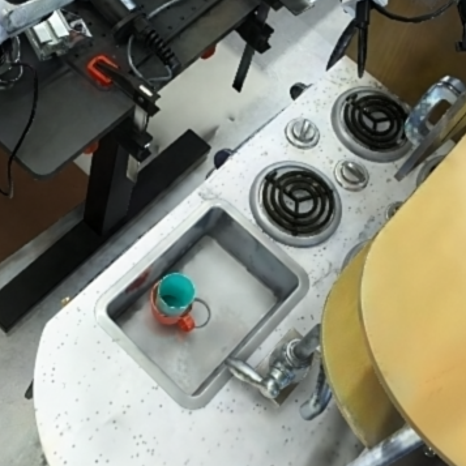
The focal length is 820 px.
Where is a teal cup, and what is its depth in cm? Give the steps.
Location: (176, 285)
Edge pixels: (158, 287), (190, 303)
Span in the image = √((190 − 158)² + (303 − 287)²) = 36 px
Real span ≈ 4.9 cm
Depth = focal length × real span / span in the image = 820 × 4.9 / 36 = 111.6 cm
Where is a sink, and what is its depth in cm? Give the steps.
Location: (236, 304)
Edge pixels: (152, 248), (255, 351)
Span in the image = √((255 − 152)² + (351 − 248)²) = 146 px
Real span ≈ 18.6 cm
Depth = focal length × real span / span in the image = 820 × 18.6 / 146 = 104.5 cm
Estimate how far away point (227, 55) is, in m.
2.013
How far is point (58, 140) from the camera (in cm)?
99.4
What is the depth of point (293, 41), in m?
2.075
